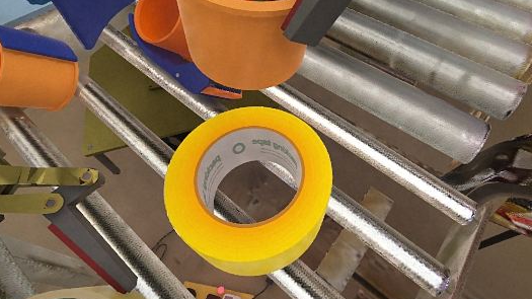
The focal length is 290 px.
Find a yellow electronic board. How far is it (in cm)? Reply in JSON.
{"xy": [212, 295], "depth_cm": 75.9}
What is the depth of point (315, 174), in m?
0.216
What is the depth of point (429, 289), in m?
0.233
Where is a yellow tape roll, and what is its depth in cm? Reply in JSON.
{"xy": [196, 193], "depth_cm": 20.4}
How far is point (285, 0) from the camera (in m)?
0.121
